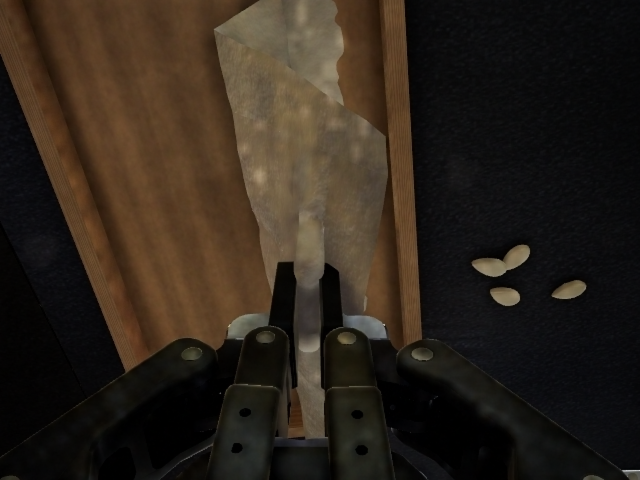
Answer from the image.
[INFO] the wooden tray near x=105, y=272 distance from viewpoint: 0.287 metres
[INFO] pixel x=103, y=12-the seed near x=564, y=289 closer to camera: pixel x=103, y=12
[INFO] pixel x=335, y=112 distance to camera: 0.165 metres
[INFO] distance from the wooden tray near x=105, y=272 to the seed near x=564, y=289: 0.241 metres
